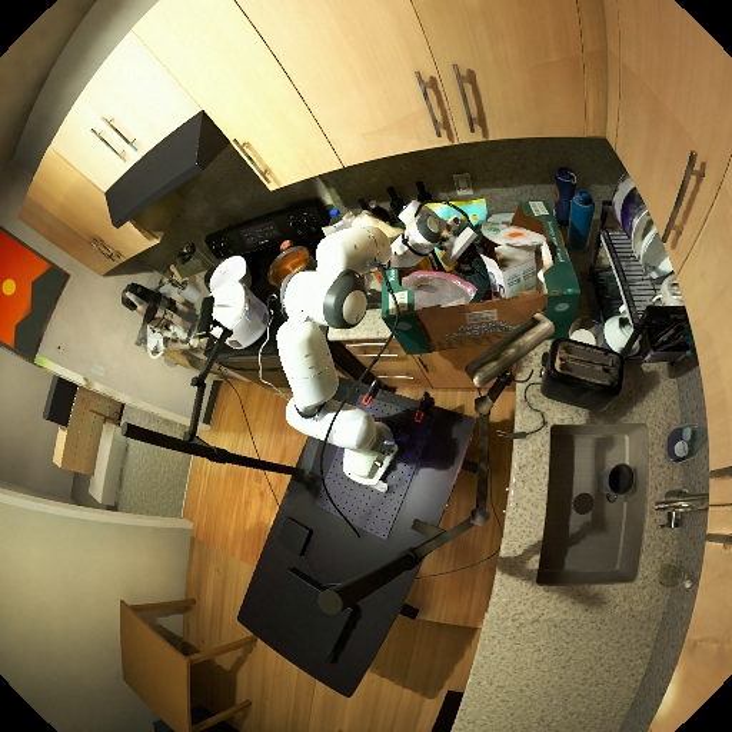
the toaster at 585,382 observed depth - 0.78 m.
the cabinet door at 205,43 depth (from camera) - 0.48 m.
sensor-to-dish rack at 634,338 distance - 0.69 m.
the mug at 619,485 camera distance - 0.92 m.
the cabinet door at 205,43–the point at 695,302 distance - 1.22 m.
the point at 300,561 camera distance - 1.09 m.
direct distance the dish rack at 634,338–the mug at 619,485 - 0.61 m.
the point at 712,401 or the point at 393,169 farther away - The point at 393,169.
